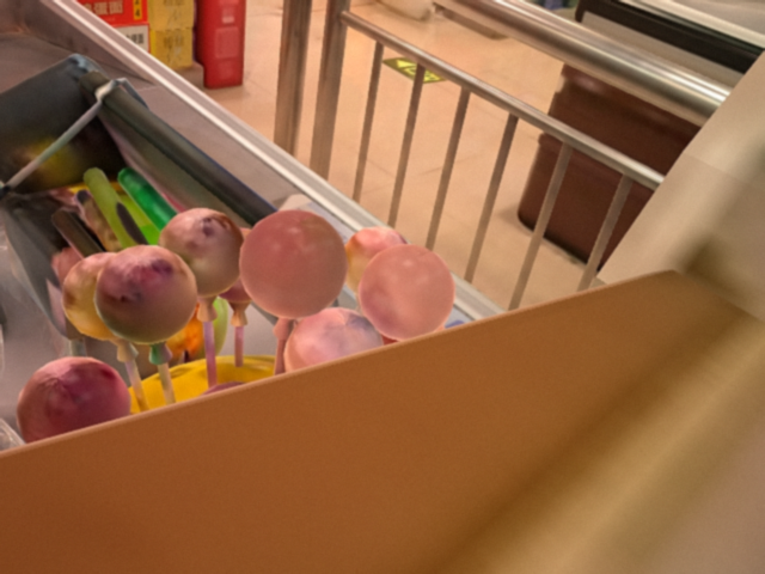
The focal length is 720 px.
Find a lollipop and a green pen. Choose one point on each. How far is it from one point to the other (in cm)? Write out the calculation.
Lollipop: pixel (157, 301), depth ~ 19.3 cm
Green pen: pixel (145, 189), depth ~ 36.6 cm
Offset across the image ~ 8.0 cm
Depth offset = 36.6 - 19.3 = 17.3 cm
Straight-line distance = sqrt(offset across the image**2 + depth offset**2) = sqrt(8.0**2 + 17.3**2) = 19.1 cm
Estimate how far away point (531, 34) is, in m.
1.409
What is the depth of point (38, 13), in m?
1.297
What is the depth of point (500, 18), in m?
1.450
